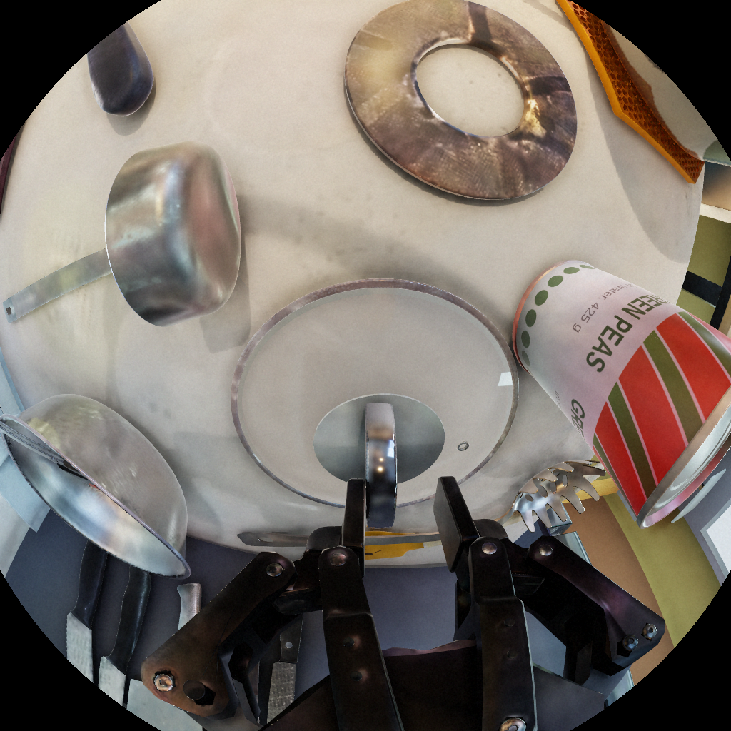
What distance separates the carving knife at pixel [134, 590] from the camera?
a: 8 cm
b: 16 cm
b
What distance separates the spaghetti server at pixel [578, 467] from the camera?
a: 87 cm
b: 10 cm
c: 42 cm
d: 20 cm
d
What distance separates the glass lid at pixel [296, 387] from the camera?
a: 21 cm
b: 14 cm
b
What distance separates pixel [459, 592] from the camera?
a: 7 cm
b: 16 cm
a
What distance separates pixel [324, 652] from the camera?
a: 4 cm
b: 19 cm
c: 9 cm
b
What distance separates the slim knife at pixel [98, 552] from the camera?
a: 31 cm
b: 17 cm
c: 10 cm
b
